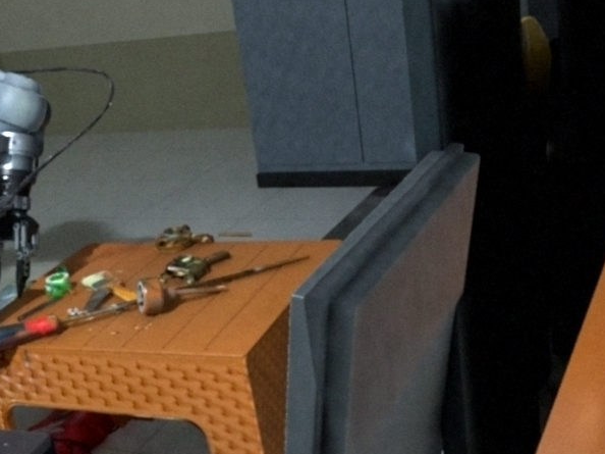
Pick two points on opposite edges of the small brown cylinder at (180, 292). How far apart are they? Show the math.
Real size ≈ 13.3 cm
Opposite edges: (136, 296), (225, 289)
Size in pixels = √((225 − 136)² + (296 − 289)²) = 89 px
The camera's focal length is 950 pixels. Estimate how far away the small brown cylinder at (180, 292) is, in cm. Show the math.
Distance = focal length × real size ÷ size in pixels = 950 × 13.3 ÷ 89 = 142.0 cm
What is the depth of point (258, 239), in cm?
278.7
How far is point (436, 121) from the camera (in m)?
1.021
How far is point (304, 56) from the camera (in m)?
3.023
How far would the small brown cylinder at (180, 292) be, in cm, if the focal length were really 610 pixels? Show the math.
Distance = focal length × real size ÷ size in pixels = 610 × 13.3 ÷ 89 = 91.2 cm
